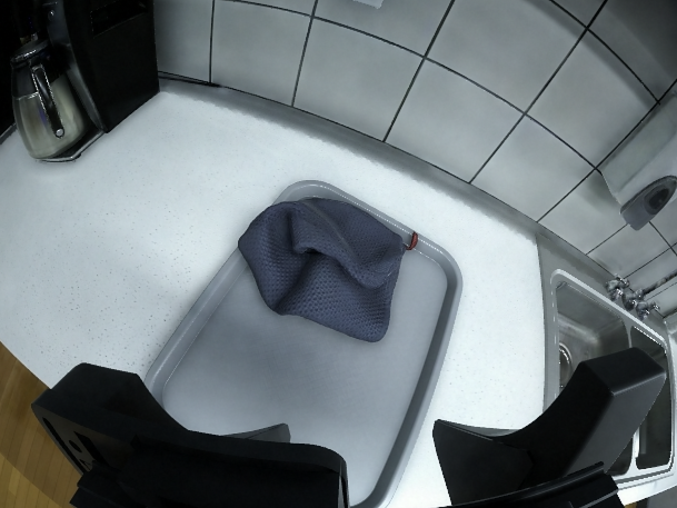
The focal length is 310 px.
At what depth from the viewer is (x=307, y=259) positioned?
38.7 centimetres

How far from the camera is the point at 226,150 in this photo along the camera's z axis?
479mm

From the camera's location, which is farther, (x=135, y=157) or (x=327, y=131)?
(x=327, y=131)

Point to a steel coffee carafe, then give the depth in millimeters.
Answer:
(36, 109), 282 millimeters

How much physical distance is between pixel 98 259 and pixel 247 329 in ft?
0.76

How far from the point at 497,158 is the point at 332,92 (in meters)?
0.34

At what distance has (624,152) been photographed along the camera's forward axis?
0.38 metres

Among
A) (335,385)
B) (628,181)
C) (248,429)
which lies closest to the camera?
(248,429)

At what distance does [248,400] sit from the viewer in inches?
11.90

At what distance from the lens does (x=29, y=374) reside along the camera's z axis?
2.469ft

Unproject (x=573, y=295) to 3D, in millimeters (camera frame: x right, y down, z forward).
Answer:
(552, 94, 574)

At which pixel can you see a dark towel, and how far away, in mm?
(330, 259), 369 mm

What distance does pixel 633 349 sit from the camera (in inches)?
1.55

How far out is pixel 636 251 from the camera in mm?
547

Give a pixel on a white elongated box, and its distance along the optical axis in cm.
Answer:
(638, 205), 36.3 cm

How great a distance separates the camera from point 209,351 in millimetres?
317

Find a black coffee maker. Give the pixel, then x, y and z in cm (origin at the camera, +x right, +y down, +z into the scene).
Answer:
[102,27], at (-37.6, -36.4, 29.3)

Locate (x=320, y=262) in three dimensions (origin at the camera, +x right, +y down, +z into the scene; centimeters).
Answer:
(-2.0, 1.0, 34.9)

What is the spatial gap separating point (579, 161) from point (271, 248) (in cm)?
59.1

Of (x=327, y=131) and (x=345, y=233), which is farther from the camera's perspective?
(x=327, y=131)

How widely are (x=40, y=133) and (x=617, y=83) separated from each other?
3.185 feet
